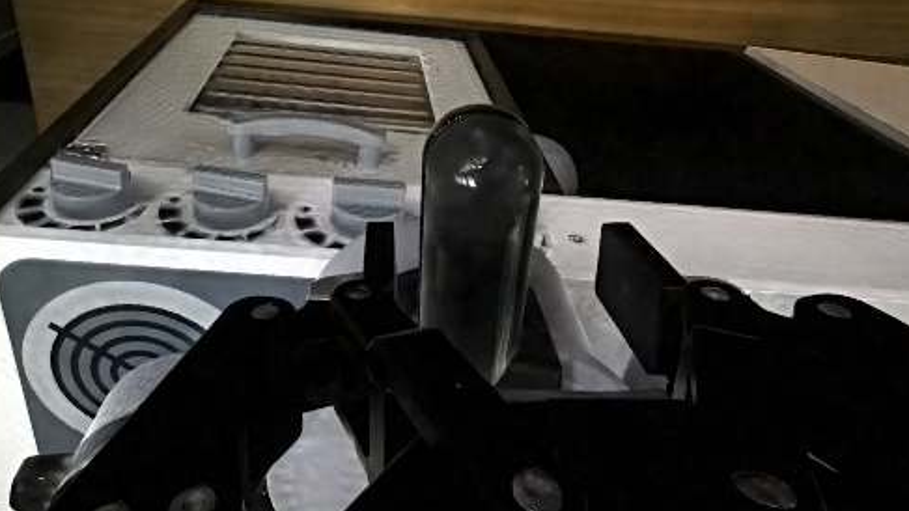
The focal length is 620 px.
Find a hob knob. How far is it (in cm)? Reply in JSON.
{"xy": [69, 178], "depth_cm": 31.5}
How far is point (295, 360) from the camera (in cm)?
11.4
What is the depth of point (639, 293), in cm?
13.9
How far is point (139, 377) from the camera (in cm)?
28.2
